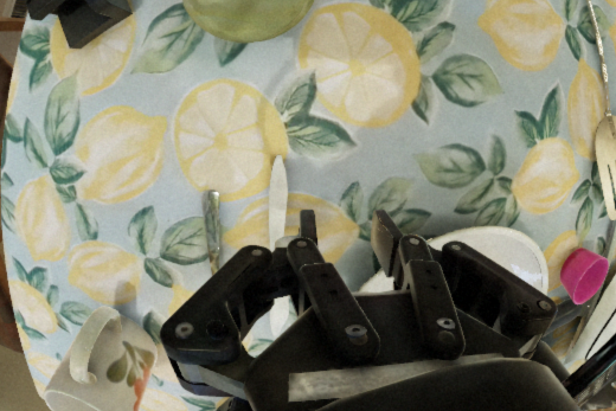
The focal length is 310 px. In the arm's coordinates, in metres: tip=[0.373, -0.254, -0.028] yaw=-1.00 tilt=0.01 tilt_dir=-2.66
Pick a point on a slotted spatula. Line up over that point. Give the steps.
Slotted spatula: pixel (608, 130)
Spot straight below the gripper: (333, 199)
Gap right in the picture ≈ 0.262 m
Gap up in the picture ≈ 0.077 m
Picture right, in the arm's axes = (cos(yaw), sin(yaw)) = (cos(-1.00), sin(-1.00)) = (0.540, -0.841)
Picture up, in the arm's axes = (-sin(yaw), cos(yaw)) = (0.841, 0.540)
Move = gap right * picture right + gap up * picture up = 0.262 * (0.540, -0.841) + 0.077 * (0.841, 0.540) = (0.206, -0.179) m
Target = tip + move = (0.373, -0.254) + (0.206, -0.179) = (0.579, -0.433) m
Distance to move = sqrt(0.206^2 + (-0.179)^2) = 0.273 m
Lined up already (within 0.02 m)? 0.273 >= 0.02, so no
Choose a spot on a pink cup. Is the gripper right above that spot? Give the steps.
Pink cup: pixel (584, 284)
Spot straight below the gripper: (333, 199)
Gap right in the picture ≈ 0.296 m
Gap up in the picture ≈ -0.090 m
Picture right, in the arm's axes = (cos(yaw), sin(yaw)) = (cos(-1.00), sin(-1.00)) = (0.540, -0.841)
Picture up, in the arm's axes = (-sin(yaw), cos(yaw)) = (0.841, 0.540)
Move = gap right * picture right + gap up * picture up = 0.296 * (0.540, -0.841) + (-0.090) * (0.841, 0.540) = (0.084, -0.298) m
Target = tip + move = (0.373, -0.254) + (0.084, -0.298) = (0.457, -0.552) m
Distance to move = sqrt(0.084^2 + (-0.298)^2) = 0.310 m
Lined up (within 0.02 m)? 0.310 >= 0.02, so no
